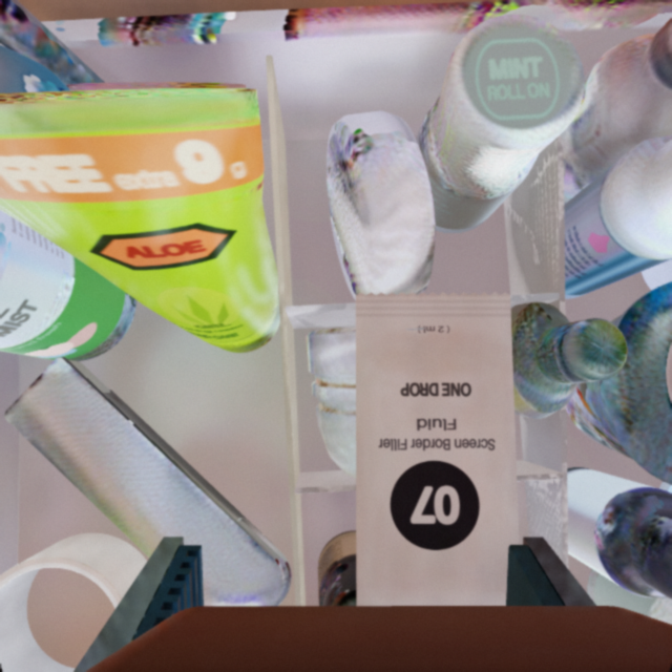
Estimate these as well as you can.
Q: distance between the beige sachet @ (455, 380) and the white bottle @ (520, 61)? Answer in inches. about 3.0 inches
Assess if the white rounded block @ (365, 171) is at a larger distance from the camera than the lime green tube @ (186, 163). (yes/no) yes
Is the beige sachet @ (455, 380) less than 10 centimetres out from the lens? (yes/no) no
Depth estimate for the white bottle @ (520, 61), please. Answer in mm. about 147 millimetres
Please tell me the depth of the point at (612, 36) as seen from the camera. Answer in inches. about 6.6 inches
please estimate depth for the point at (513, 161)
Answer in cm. about 15.7 centimetres
